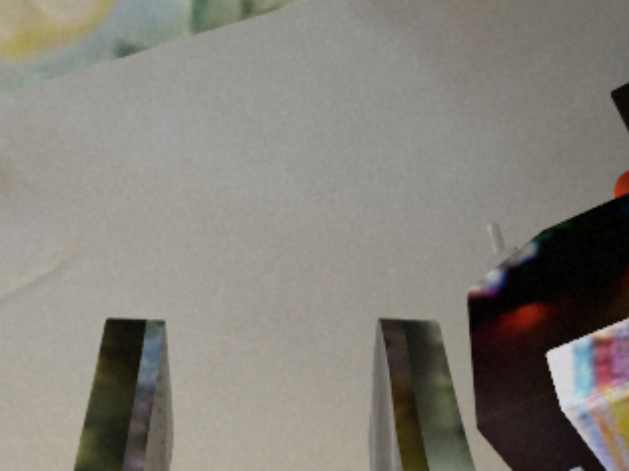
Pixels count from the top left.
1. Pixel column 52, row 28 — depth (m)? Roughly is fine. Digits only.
0.27
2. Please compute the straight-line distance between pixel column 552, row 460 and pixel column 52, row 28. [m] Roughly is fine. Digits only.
0.27
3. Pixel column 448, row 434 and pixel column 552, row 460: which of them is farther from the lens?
pixel column 552, row 460
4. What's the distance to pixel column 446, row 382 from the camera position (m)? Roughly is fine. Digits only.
0.11
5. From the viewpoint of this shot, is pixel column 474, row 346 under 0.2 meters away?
No
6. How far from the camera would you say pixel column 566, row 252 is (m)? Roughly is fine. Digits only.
0.44
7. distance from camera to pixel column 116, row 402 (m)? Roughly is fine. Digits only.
0.10
